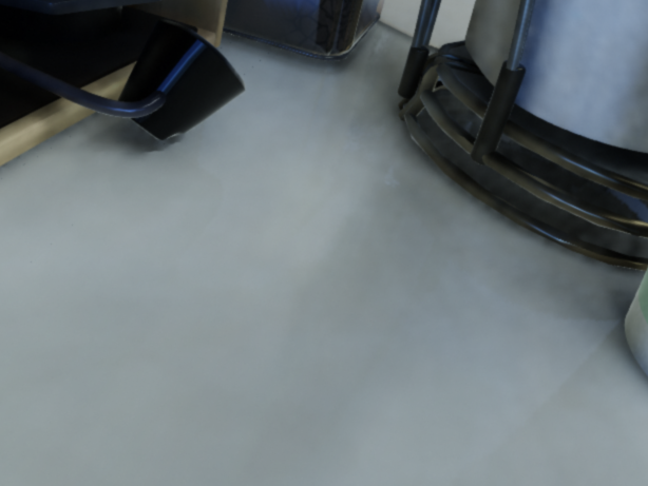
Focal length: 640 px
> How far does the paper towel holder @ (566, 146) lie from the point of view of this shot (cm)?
About 23.1 cm.
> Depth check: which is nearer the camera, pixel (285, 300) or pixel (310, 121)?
That's pixel (285, 300).
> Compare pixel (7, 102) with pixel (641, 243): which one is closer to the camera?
Pixel (7, 102) is the nearer one.
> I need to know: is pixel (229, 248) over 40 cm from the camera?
No
